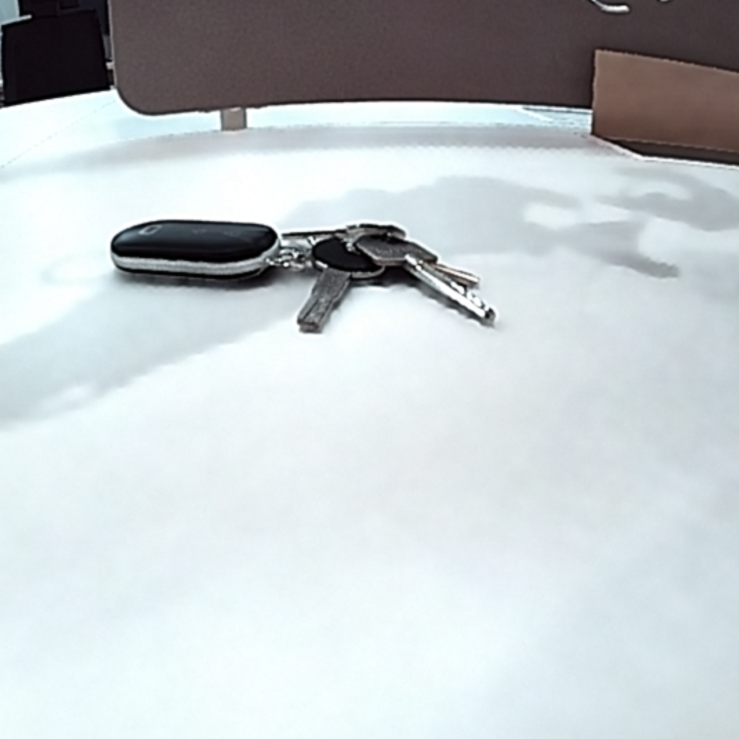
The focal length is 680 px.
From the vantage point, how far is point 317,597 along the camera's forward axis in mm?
110

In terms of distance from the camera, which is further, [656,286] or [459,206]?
[459,206]

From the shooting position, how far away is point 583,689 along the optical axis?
92 mm

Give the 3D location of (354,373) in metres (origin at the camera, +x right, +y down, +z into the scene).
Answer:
(-0.004, 0.001, 0.177)

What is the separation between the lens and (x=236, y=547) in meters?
0.12

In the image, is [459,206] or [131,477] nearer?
[131,477]

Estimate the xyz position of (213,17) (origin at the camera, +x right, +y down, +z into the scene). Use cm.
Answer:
(-12.9, -29.8, 50.8)

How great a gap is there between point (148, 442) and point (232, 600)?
0.177ft

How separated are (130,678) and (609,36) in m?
0.65

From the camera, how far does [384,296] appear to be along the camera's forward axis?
0.22 m

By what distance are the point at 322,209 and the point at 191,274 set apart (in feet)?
0.34

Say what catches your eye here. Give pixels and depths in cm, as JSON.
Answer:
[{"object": "cable hatch lid", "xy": [666, 105], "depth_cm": 56.8}]

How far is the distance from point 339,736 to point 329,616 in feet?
0.08

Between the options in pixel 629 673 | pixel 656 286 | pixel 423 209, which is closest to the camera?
pixel 629 673

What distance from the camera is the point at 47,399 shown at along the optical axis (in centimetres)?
16.6

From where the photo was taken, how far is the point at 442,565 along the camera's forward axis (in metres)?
0.12

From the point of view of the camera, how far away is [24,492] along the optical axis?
0.434 feet

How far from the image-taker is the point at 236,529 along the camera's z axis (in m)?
0.12
